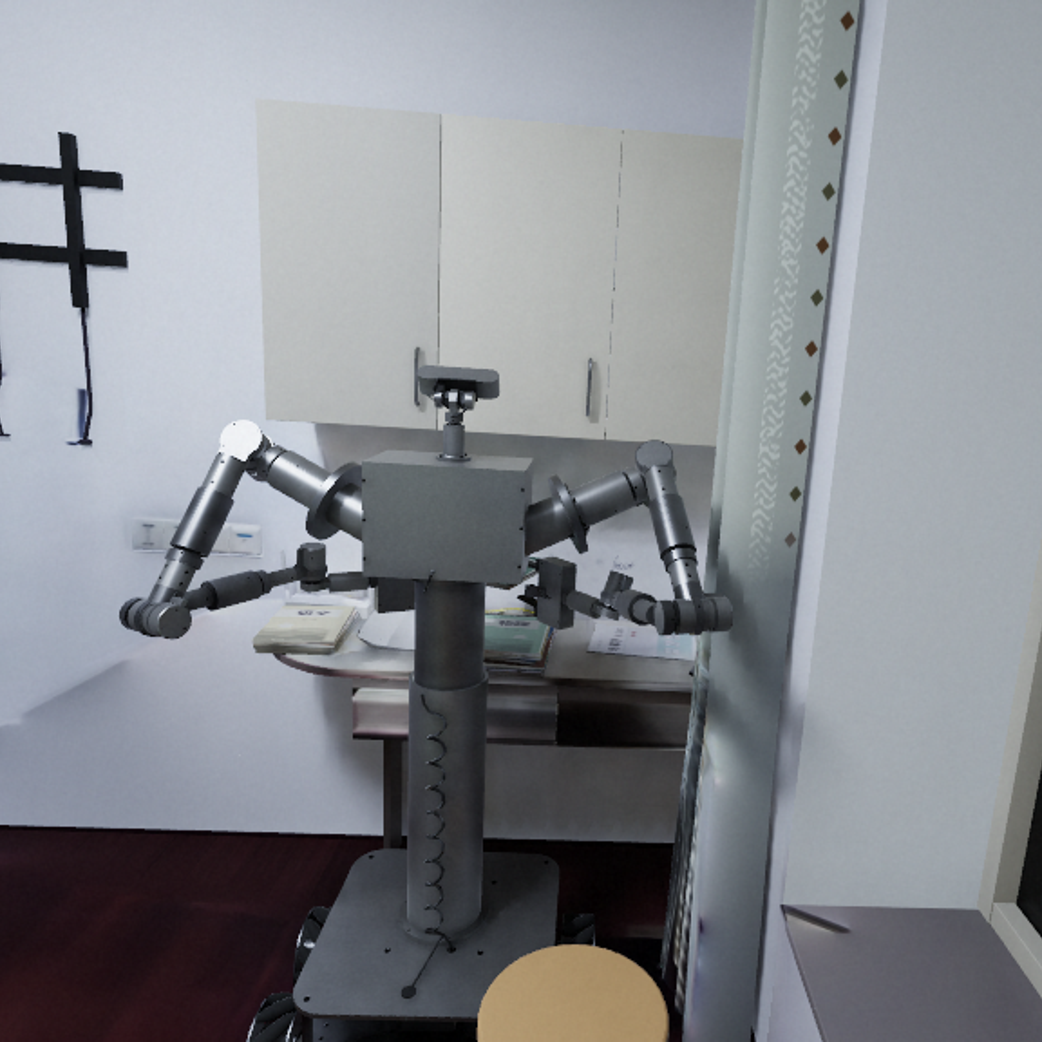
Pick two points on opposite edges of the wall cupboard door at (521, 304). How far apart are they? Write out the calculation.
Actual size: about 69.6 cm
Edge pixels: (514, 433), (532, 121)
Size in the image = sqrt((532 - 514)^2 + (433 - 121)^2) = 313 px
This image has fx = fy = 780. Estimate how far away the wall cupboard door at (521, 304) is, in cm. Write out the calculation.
Distance = focal length * actual size / size in the image = 780 * 69.6 / 313 = 173.4 cm
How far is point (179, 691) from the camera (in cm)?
227.7
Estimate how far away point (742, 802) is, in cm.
164.5
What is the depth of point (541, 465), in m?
2.197
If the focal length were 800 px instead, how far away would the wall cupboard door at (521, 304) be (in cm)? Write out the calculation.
Distance = focal length * actual size / size in the image = 800 * 69.6 / 313 = 177.9 cm
